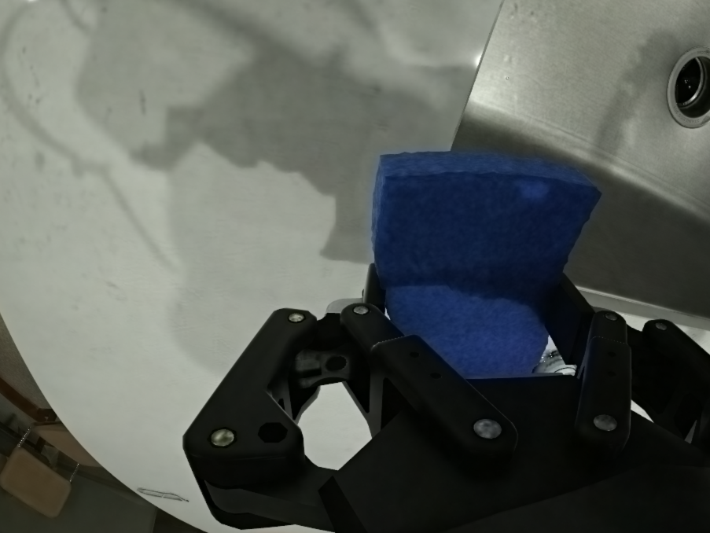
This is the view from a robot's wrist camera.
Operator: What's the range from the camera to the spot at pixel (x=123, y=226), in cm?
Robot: roughly 23.3 cm
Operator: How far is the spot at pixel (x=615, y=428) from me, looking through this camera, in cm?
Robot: roughly 6.4 cm
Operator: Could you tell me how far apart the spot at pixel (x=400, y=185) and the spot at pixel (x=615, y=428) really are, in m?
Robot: roughly 0.084 m
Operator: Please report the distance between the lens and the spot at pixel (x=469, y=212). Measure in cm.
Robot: roughly 12.0 cm
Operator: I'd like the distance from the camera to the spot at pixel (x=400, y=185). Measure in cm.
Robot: roughly 11.5 cm
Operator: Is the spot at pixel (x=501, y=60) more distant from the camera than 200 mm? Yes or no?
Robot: yes
